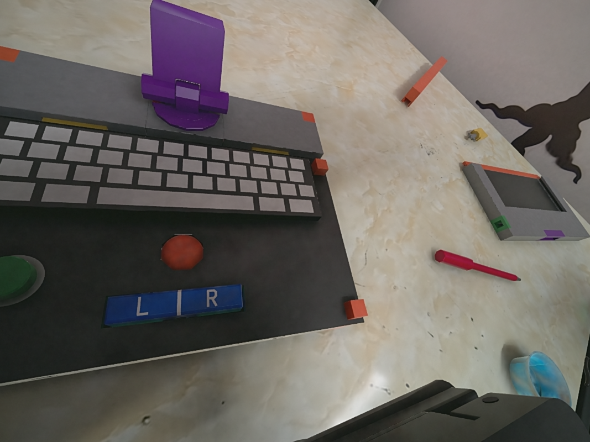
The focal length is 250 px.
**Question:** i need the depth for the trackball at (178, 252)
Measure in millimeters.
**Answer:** 133 mm

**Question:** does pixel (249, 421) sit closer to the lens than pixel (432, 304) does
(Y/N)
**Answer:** Y

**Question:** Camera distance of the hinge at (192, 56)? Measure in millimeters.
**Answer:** 158 mm

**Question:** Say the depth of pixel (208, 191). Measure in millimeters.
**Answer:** 154 mm

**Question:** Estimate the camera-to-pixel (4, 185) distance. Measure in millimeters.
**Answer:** 119 mm

